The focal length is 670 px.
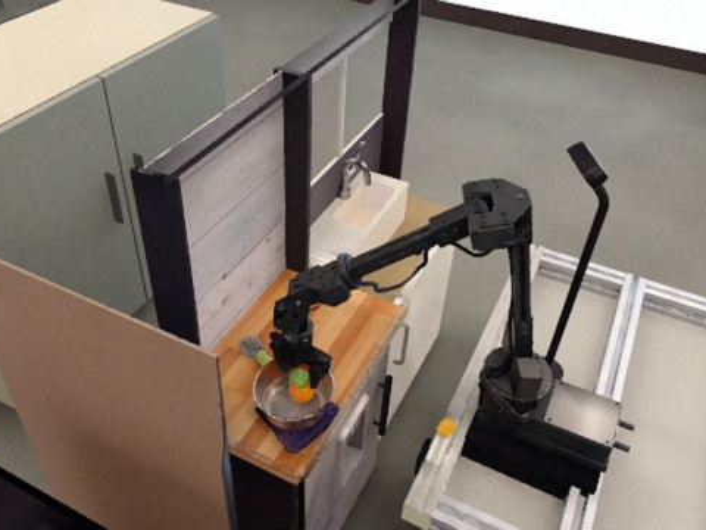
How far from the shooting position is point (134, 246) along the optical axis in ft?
5.71

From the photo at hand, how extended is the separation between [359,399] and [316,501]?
18.5 cm

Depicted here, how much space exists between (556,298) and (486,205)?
0.59 meters

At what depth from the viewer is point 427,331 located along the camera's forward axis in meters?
1.69

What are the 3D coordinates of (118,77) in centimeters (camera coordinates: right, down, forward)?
(-52.4, -41.9, 148.9)

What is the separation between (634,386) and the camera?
45.58 inches

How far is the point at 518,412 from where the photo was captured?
3.180 ft

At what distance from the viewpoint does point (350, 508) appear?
4.695 feet

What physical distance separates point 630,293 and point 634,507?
1.472 ft

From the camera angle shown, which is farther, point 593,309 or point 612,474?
point 593,309

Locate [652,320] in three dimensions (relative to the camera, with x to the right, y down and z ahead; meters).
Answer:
(0.565, 0.104, 1.286)

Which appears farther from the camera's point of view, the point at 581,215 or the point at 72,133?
the point at 581,215

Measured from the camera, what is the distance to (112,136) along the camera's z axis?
5.026 feet

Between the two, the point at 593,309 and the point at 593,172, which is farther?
the point at 593,309

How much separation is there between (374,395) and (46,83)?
3.101ft

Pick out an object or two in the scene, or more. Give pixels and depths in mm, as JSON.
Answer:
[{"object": "toy", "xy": [294, 389], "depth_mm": 1000}]

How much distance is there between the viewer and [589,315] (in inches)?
50.64

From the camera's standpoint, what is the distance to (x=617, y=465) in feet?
3.39
